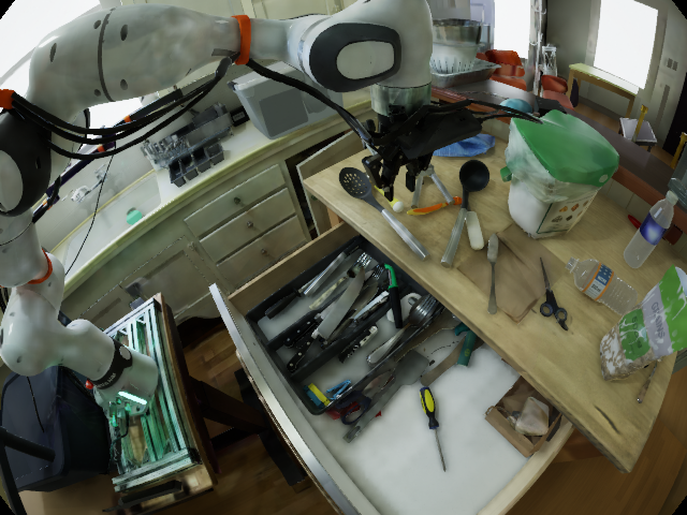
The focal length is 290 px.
- Tell me which of the knife at <291, 340> and the slotted spoon at <409, 236> is more distant from the lens. Reply in plain English.
- Between the knife at <291, 340> and the slotted spoon at <409, 236>, the greater distance from the camera belongs to the knife.
- Camera distance of the kitchen drawer at <289, 235>? Reply in plain English.
- The kitchen drawer at <289, 235> lies at roughly 143.0 centimeters from the camera.
- Does the green white container at <576, 166> sit beyond the 17 centimeters mark from the camera? Yes or no?
- yes
- How much distance separates the camera from the brown paper at <516, 292>? Reply in plain English.
- The camera sees the brown paper at <516, 292> at a depth of 48.0 centimeters.
- Need depth of point <247, 499> from the camera. Reply in plain English.
- Looking through the camera, point <247, 499> is about 94.8 centimeters away.
- Which object has the greater depth, point <307, 298> or point <375, 475>? Reply in plain English.
- Seen from the camera, of point <307, 298> and point <375, 475> the further one is point <307, 298>.
